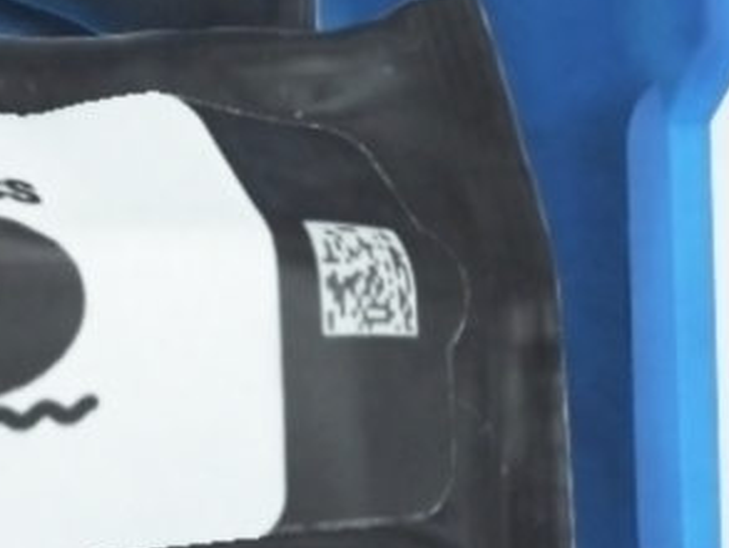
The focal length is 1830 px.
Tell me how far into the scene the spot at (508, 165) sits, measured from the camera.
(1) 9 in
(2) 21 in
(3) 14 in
1
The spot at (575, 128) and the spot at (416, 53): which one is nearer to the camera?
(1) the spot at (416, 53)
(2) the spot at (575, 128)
1
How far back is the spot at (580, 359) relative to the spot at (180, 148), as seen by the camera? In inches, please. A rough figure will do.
4 in
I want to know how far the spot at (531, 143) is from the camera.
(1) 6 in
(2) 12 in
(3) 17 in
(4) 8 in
2
